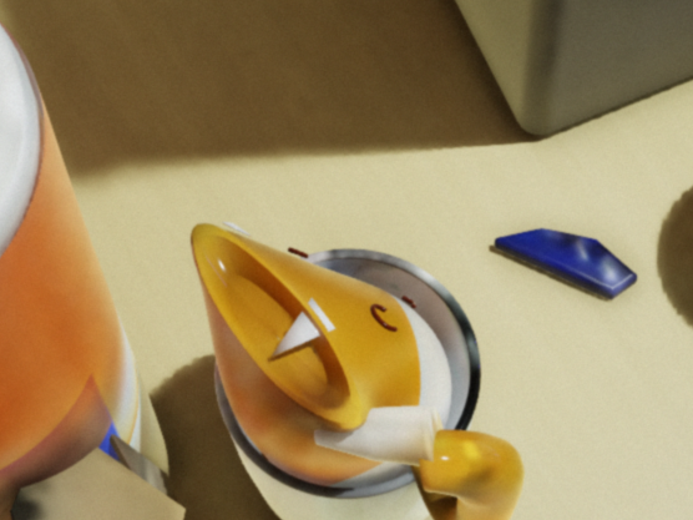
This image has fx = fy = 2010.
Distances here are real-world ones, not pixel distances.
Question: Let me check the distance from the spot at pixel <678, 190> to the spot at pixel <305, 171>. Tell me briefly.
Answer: My estimate is 5.8 in.

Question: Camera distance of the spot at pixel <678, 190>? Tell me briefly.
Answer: Somewhere near 31.1 in.

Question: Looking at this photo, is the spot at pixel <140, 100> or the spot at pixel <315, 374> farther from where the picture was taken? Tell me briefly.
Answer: The spot at pixel <140, 100> is more distant.

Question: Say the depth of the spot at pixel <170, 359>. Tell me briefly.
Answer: It's about 30.3 in away.

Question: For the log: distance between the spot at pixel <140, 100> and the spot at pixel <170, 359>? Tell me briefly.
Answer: My estimate is 4.5 in.

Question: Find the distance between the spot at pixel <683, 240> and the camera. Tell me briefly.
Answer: Estimated at 30.8 in.

